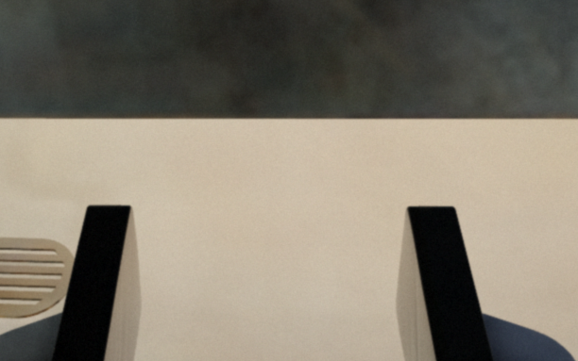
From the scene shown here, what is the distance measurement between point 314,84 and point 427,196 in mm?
626

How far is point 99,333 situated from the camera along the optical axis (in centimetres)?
13.2

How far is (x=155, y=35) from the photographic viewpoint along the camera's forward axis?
18.4 centimetres

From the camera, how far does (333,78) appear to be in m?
0.190

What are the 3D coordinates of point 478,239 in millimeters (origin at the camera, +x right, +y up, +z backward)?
(151, -47, -831)

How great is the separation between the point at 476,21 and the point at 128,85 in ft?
0.210

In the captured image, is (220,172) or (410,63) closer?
(410,63)

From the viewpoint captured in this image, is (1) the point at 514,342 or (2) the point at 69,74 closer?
(1) the point at 514,342

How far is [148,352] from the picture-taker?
35.57 inches

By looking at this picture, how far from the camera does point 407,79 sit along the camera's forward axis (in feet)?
0.624

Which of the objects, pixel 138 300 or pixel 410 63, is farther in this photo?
pixel 410 63

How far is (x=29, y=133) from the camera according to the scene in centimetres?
77.5

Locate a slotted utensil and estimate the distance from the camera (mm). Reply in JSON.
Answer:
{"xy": [7, 311], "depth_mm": 667}

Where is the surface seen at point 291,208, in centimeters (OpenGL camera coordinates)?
(0.2, -2.2, -81.4)

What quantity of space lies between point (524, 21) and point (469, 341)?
0.073 m

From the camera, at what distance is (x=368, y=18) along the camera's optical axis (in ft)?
0.599

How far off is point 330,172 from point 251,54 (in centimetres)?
61.0

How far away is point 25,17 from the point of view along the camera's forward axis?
18.2 centimetres
